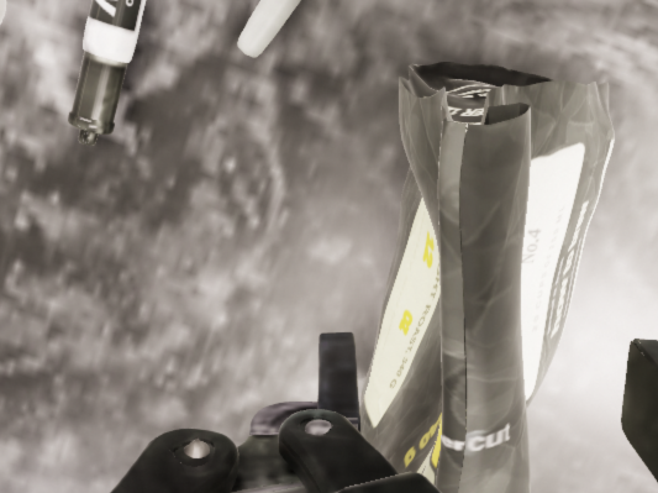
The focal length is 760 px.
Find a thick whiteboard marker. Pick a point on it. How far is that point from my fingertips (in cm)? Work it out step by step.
Where the fingertips would meet: at (483, 367), depth ≈ 16.8 cm
Thick whiteboard marker: at (105, 31), depth ≈ 24.9 cm
Ahead = object depth - fingertip depth = 24.9 - 16.8 = 8.1 cm
Right of the fingertips ≈ -10.5 cm
Down from the fingertips ≈ -9.8 cm
Straight-line distance = √(ahead² + right² + down²) = √(8.1² + (-10.5)² + (-9.8)²) = 16.5 cm
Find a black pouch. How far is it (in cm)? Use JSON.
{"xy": [503, 274], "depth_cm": 15.4}
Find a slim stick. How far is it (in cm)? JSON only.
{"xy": [261, 26], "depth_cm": 25.2}
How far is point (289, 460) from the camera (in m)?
0.114
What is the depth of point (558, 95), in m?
0.199
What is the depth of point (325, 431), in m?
0.116
